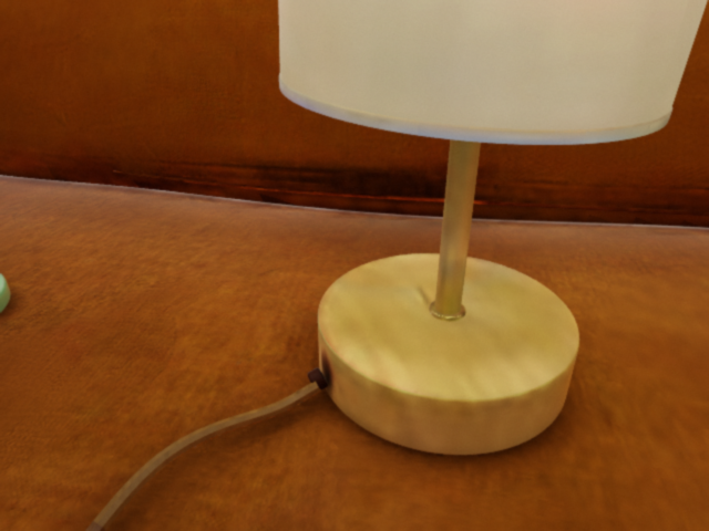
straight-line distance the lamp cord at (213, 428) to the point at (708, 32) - 41.1 cm
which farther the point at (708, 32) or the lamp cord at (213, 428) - the point at (708, 32)
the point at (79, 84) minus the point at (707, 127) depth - 9.0 cm
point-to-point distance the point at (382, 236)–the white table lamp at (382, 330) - 17.6 cm
